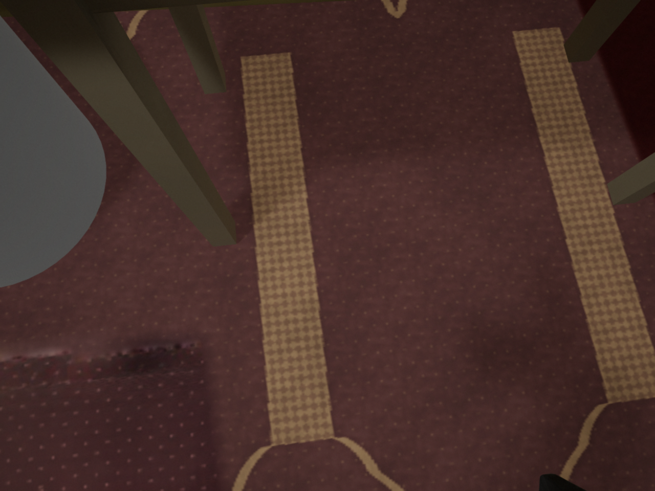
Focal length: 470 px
- Estimate depth: the point at 169,4. (Unit: cm) Roughly is fine. Just the number.
= 33
- How much farther from the camera is the point at 199,188 than the point at 148,90? (Unit: cm) Roughly is fine. Just the number.
= 17
- camera to the point at 172,155 distance pls
(Unit: cm) Roughly is fine. Just the number.
= 52
